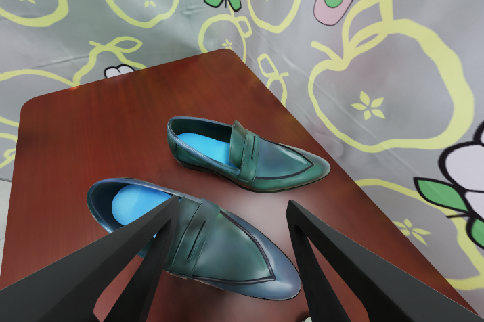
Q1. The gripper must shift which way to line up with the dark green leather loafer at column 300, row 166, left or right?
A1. right

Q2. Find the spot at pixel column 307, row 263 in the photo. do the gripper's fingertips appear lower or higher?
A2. higher

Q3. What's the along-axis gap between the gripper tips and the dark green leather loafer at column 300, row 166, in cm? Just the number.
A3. 16.1

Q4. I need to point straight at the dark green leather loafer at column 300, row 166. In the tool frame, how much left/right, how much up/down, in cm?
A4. right 12.0 / down 6.8

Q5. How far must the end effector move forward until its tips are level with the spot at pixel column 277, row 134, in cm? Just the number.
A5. 27.1

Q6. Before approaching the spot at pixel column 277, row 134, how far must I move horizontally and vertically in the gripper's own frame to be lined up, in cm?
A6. right 10.2 / down 4.6

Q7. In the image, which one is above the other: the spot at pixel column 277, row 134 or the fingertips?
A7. the spot at pixel column 277, row 134

